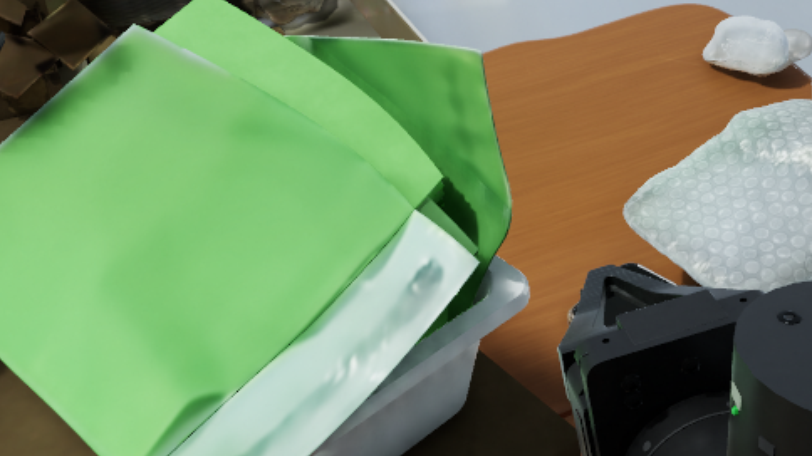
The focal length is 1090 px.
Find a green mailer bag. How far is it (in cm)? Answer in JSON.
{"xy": [232, 248], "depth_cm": 48.6}
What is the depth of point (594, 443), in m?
0.340
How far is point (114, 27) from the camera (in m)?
2.408
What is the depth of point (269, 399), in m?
0.438
